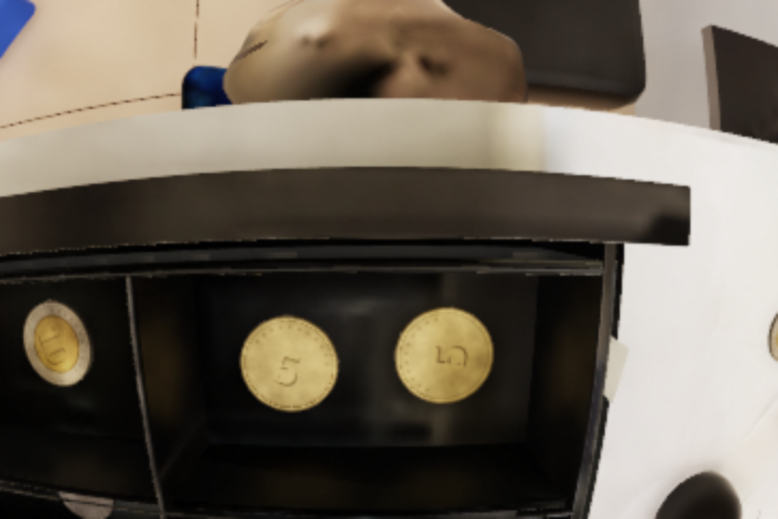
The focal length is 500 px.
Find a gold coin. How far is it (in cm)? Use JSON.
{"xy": [285, 381], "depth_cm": 13.4}
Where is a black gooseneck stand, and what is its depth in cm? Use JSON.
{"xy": [695, 513], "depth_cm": 16.5}
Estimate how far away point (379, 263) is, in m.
0.093
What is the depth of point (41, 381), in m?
0.137
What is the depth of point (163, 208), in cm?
8.6
